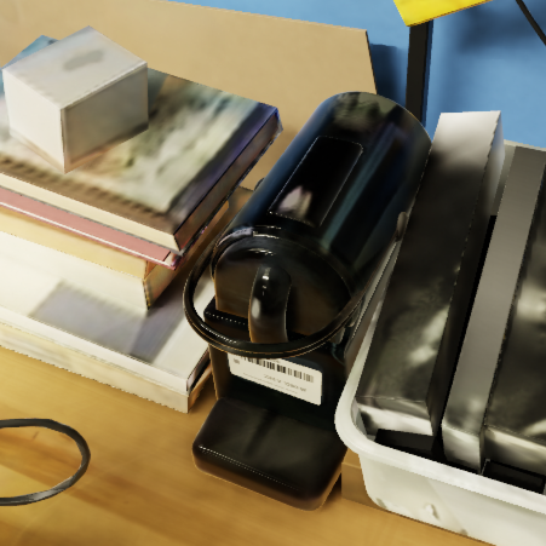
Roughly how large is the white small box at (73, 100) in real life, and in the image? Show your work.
Real size ~ 12.7 cm
Opposite edges: (9, 133), (147, 63)
Size in the image = sqrt((147 - 9)**2 + (133 - 63)**2) = 155 px
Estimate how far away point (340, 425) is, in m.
0.667
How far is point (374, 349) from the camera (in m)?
0.698
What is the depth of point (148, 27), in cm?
123.4
